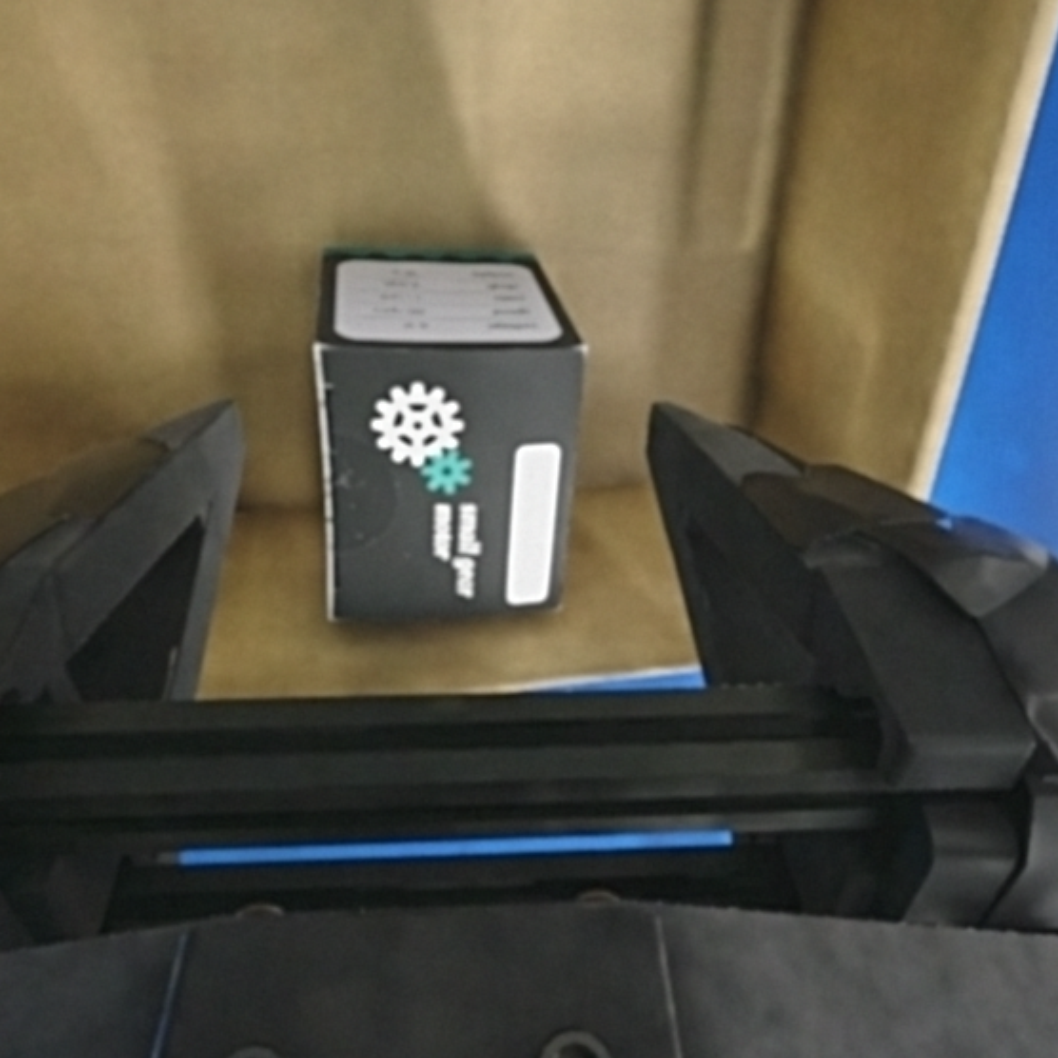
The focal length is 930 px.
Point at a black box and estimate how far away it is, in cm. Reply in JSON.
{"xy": [406, 332], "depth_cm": 16.2}
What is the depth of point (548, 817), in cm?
8.8
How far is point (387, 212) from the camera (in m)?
0.20
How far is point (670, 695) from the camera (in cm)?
9.2
